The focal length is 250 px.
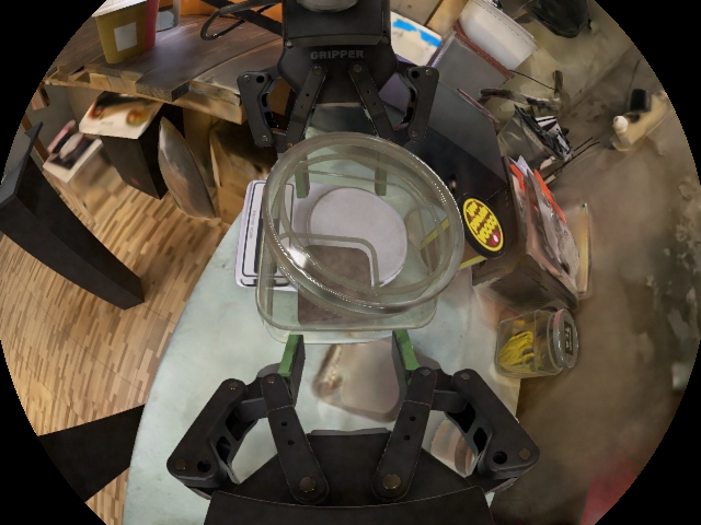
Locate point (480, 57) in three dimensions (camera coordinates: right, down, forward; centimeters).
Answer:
(30.7, -48.6, 38.3)

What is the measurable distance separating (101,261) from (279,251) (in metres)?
0.998

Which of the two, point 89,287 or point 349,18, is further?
point 89,287

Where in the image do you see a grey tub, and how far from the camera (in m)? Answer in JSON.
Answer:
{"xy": [470, 79], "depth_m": 0.445}

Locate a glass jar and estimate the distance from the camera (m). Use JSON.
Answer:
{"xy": [515, 340], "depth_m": 0.326}

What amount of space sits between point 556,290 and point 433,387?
34.8 centimetres

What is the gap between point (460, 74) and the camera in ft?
1.459

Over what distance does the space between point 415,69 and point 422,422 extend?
0.645 ft

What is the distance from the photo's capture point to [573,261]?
0.301 metres

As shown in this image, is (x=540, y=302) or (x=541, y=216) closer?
(x=541, y=216)

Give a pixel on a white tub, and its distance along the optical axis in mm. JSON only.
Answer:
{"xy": [502, 41], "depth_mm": 325}

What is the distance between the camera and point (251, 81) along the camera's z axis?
127 mm

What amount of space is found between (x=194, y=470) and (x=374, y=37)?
210mm

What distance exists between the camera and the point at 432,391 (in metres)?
0.094

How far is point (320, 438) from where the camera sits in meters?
0.077

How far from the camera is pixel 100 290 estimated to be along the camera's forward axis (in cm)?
61.6

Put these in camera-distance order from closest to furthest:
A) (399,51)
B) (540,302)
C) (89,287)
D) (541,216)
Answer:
1. (541,216)
2. (540,302)
3. (399,51)
4. (89,287)

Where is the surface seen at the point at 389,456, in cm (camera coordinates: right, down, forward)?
(1.3, 6.4, 6.3)

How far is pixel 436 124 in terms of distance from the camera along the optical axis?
0.350 m

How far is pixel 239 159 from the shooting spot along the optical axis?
0.701 meters
